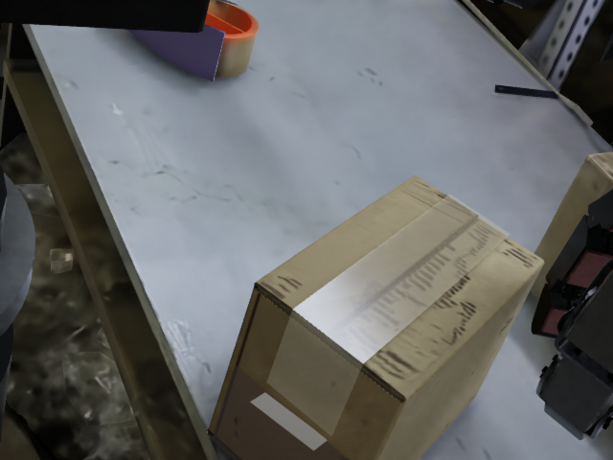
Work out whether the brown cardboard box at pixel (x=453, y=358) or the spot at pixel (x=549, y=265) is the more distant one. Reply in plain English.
The spot at pixel (x=549, y=265) is deeper.
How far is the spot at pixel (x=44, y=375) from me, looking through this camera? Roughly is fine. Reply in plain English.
The depth is 106cm.
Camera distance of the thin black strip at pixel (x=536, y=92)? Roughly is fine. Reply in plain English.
122cm, roughly.
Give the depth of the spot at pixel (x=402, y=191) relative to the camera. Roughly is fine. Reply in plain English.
Its depth is about 70cm.
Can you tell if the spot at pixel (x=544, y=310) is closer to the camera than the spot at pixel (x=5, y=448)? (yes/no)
Yes.
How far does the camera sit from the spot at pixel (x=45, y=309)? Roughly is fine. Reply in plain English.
111cm from the camera.
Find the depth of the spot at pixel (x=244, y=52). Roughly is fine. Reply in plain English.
It's 104cm away.
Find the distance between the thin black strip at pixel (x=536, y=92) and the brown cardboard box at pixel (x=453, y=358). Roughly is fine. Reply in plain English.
My estimate is 71cm.
